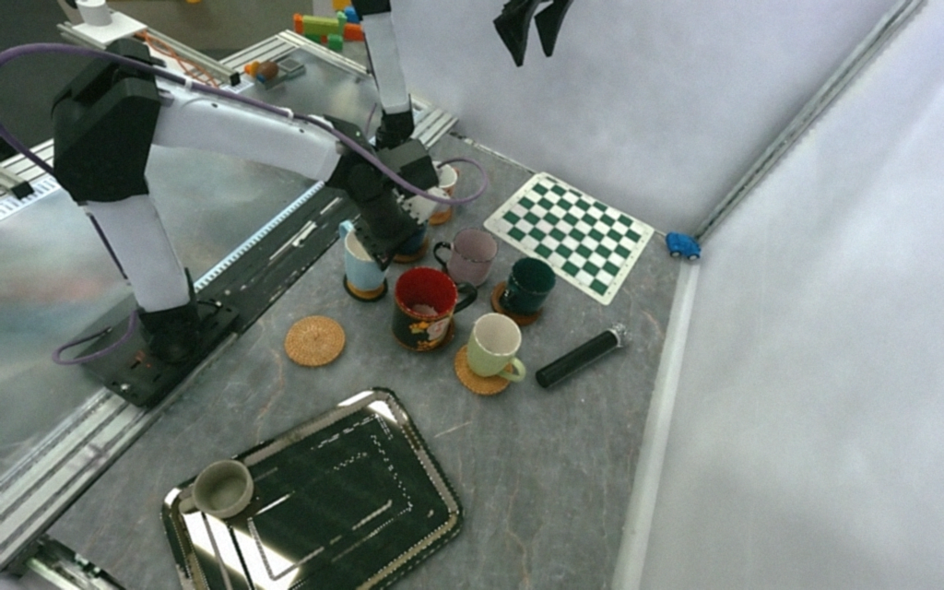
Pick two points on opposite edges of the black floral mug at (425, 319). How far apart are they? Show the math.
Real size ~ 14.6 cm
Edge pixels: (414, 350), (442, 273)
Apparent size = sqrt((442 - 414)**2 + (350 - 273)**2) = 82 px
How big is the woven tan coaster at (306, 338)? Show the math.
Real size ~ 9.8 cm
Edge pixels: (290, 329), (339, 354)
Apparent size = sqrt((339 - 290)**2 + (354 - 329)**2) = 55 px
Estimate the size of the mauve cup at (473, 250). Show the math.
Real size ~ 11.3 cm
Edge pixels: (449, 272), (491, 235)
Apparent size = sqrt((491 - 449)**2 + (272 - 235)**2) = 56 px
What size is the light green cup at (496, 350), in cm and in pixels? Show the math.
Real size ~ 10.6 cm
Edge pixels: (496, 313), (496, 374)
Apparent size = 374 - 313 = 61 px
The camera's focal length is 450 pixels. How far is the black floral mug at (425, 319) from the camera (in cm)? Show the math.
Distance = focal length * real size / apparent size = 450 * 14.6 / 82 = 80.1 cm
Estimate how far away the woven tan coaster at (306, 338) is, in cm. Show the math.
Distance = focal length * real size / apparent size = 450 * 9.8 / 55 = 80.2 cm
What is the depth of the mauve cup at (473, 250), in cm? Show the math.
Distance = focal length * real size / apparent size = 450 * 11.3 / 56 = 90.8 cm
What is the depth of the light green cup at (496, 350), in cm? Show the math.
Distance = focal length * real size / apparent size = 450 * 10.6 / 61 = 78.2 cm
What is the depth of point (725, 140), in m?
1.016
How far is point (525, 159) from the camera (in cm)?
128.1
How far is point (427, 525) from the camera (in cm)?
66.0
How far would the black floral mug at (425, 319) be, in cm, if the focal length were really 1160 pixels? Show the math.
Distance = focal length * real size / apparent size = 1160 * 14.6 / 82 = 206.5 cm
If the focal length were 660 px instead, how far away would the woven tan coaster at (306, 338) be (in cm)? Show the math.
Distance = focal length * real size / apparent size = 660 * 9.8 / 55 = 117.6 cm
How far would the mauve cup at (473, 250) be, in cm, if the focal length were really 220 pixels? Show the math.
Distance = focal length * real size / apparent size = 220 * 11.3 / 56 = 44.4 cm
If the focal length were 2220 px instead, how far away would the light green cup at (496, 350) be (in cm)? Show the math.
Distance = focal length * real size / apparent size = 2220 * 10.6 / 61 = 385.8 cm
